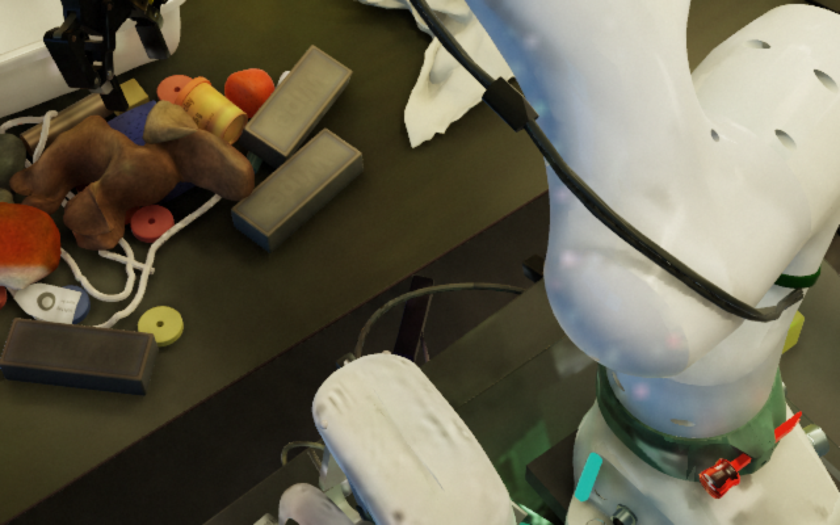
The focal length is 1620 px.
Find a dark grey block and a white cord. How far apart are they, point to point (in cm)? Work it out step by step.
Dark grey block: pixel (113, 364), depth ≈ 138.5 cm
White cord: pixel (127, 260), depth ≈ 146.9 cm
Gap in the image plane ≈ 8.9 cm
Depth gap = 146.9 - 138.5 = 8.4 cm
Total distance = √(gap in the image plane² + depth gap²) = √(8.9² + 8.4²) = 12.2 cm
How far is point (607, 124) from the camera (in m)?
0.827
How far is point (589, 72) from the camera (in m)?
0.824
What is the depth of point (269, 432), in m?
2.202
